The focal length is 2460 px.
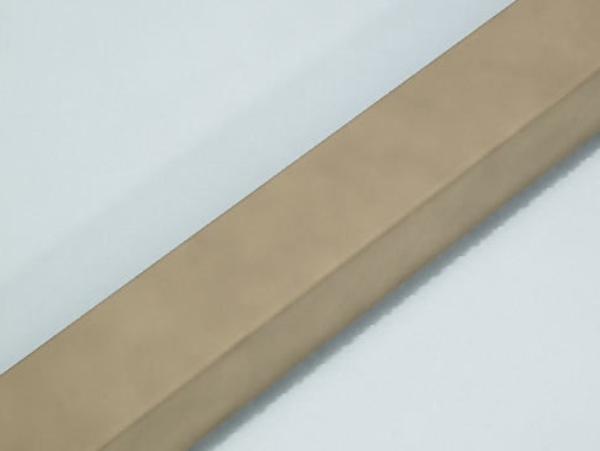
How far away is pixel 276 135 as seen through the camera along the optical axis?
2.115 ft

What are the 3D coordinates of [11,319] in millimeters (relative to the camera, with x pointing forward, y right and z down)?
(609, -71, 23)

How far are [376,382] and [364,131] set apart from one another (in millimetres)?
62

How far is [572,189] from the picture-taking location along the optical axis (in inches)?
25.12

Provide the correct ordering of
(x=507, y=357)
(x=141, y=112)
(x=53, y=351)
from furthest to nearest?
(x=141, y=112)
(x=507, y=357)
(x=53, y=351)

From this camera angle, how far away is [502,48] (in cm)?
62.1

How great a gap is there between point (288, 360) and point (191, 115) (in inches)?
3.31

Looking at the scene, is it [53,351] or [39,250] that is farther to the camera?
[39,250]

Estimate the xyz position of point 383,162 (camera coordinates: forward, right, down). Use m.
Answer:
(0.599, 0.020, -0.015)

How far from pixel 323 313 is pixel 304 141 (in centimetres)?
6.7

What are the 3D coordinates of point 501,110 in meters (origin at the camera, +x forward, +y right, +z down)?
(0.609, 0.050, -0.028)

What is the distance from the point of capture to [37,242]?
62.3 cm

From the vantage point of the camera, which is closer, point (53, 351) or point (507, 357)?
point (53, 351)

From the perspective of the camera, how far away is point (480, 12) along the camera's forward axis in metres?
0.671

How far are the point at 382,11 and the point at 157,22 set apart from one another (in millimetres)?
61

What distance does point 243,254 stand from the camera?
1.909 ft

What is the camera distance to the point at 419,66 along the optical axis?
660 mm

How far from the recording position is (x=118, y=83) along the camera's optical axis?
2.141 feet

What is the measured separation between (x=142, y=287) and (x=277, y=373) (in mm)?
43

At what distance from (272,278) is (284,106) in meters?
0.085

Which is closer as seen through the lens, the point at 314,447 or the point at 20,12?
the point at 314,447

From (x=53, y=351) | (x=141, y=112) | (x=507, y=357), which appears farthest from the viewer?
(x=141, y=112)

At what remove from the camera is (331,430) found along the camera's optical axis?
23.39 inches
